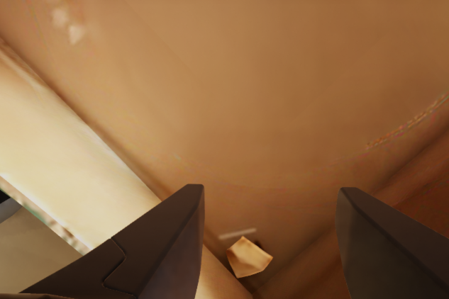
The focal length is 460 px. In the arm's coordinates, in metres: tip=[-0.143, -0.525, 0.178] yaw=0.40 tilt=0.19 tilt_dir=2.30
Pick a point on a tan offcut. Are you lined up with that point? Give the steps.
Tan offcut: at (243, 251)
Spot straight below the gripper: (269, 132)
Offset right in the image ≈ -0.009 m
Offset up in the image ≈ -0.056 m
Image right, in the arm's axes = (cos(yaw), sin(yaw)) = (cos(0.40), sin(0.40)) = (0.921, 0.389)
Image up, in the arm's axes = (-sin(yaw), cos(yaw)) = (-0.389, 0.921)
Move = offset right × image right + offset up × image up = -0.009 × (0.921, 0.389) + (-0.056) × (-0.389, 0.921) = (0.013, -0.055) m
Target = tip + move = (-0.143, -0.525) + (0.013, -0.055) = (-0.130, -0.580) m
Distance to move = √(0.013² + (-0.055)²) = 0.057 m
Lined up (within 0.02 m)? 0.057 ≥ 0.02, so no
